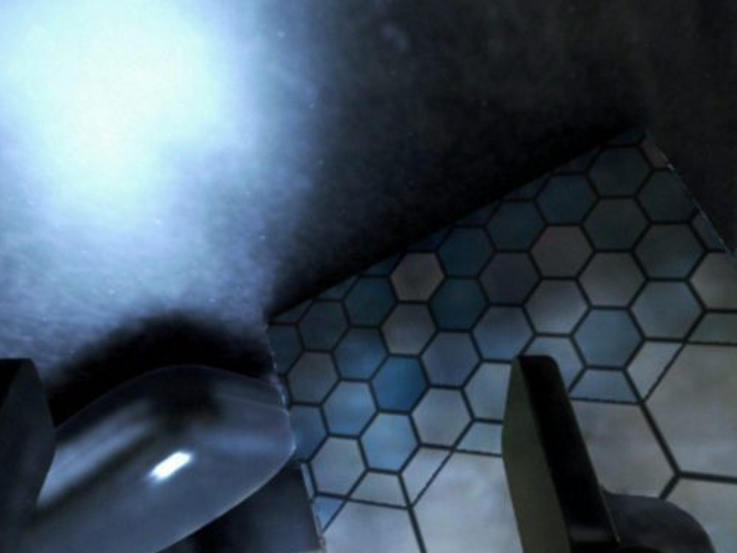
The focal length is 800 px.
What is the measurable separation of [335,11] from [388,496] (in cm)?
10.4

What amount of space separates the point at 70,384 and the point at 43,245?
6.0 centimetres

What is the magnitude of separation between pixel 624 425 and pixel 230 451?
9.6 cm

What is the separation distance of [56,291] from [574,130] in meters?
0.122

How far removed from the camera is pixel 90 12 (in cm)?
11.8

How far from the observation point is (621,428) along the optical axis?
163mm

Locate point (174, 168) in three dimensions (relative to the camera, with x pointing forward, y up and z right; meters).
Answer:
(0.152, 0.021, -0.037)

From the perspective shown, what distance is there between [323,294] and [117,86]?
8.7 centimetres

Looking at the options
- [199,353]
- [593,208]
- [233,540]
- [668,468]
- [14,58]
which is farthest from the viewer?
[233,540]

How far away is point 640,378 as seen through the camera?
16.6 centimetres

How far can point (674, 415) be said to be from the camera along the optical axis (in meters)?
0.160

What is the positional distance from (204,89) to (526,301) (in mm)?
87

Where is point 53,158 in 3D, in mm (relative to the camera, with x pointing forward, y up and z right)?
(140, 21, -56)

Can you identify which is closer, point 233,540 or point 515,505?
point 515,505

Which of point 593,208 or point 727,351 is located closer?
point 727,351

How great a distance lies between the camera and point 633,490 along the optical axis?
158mm

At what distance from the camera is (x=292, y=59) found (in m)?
0.139

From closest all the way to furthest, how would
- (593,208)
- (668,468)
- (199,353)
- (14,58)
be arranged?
1. (14,58)
2. (668,468)
3. (593,208)
4. (199,353)

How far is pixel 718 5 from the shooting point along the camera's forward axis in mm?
164

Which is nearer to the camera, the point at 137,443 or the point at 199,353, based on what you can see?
the point at 137,443

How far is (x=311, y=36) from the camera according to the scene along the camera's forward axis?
5.35 inches

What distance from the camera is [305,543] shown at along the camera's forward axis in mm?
296

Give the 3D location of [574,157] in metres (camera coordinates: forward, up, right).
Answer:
(0.194, 0.029, 0.050)
